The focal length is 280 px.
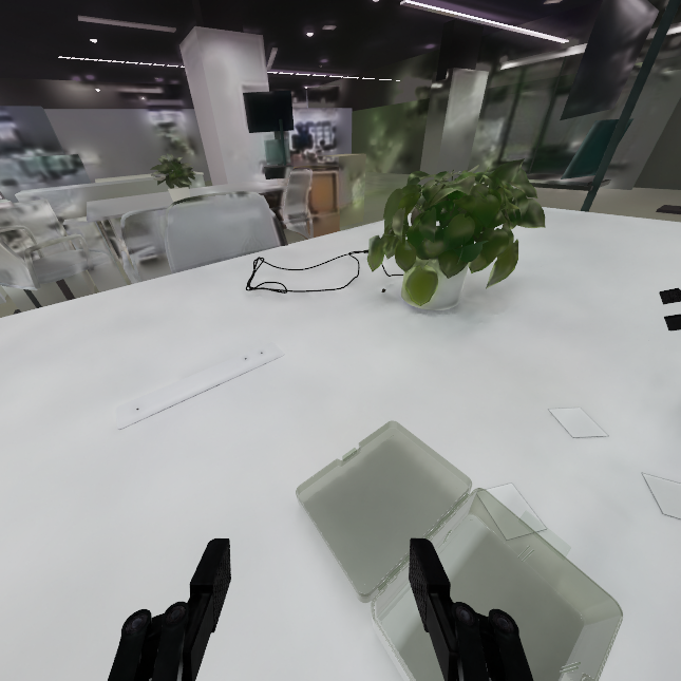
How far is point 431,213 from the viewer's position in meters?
0.533

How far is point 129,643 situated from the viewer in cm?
7.5

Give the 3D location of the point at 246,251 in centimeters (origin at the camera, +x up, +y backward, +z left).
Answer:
(37.2, -106.2, 38.3)

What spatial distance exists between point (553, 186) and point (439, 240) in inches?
53.92

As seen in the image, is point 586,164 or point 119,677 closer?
point 119,677

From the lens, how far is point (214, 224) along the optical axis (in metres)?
0.992

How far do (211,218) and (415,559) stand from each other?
1158 mm

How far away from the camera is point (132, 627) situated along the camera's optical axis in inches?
3.10

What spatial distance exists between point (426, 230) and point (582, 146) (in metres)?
1.394

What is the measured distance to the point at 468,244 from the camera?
1.786 ft

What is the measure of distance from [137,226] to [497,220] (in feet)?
5.501

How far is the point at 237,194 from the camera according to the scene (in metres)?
1.002

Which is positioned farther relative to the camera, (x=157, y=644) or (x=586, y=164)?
(x=586, y=164)

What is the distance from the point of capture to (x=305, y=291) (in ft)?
2.460

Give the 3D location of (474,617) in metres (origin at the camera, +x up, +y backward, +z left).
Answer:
(-0.080, -0.090, -0.039)

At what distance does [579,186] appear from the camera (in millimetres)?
1367
